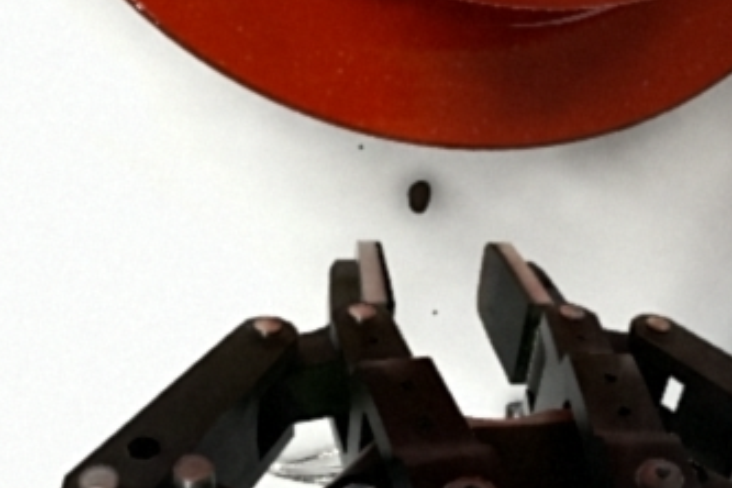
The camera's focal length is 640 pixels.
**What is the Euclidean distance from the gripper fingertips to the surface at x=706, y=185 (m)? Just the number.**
0.135

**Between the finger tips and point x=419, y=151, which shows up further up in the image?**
point x=419, y=151

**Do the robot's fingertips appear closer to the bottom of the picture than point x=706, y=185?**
yes

